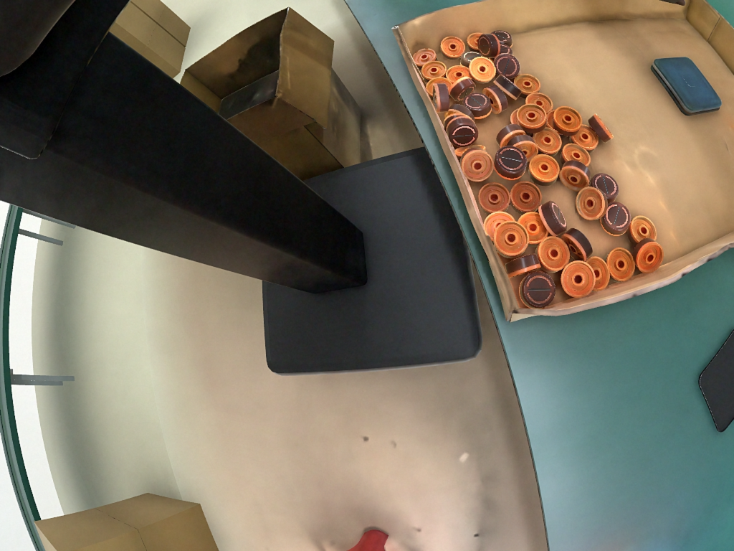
camera-to-short orange cylinder at (563, 123) distance (centimeters): 22
dist point (264, 499) to the short round cylinder at (528, 195) (centimeters): 140
the short round cylinder at (528, 195) depth (centimeters): 23
measured depth of point (652, 209) (centimeters): 20
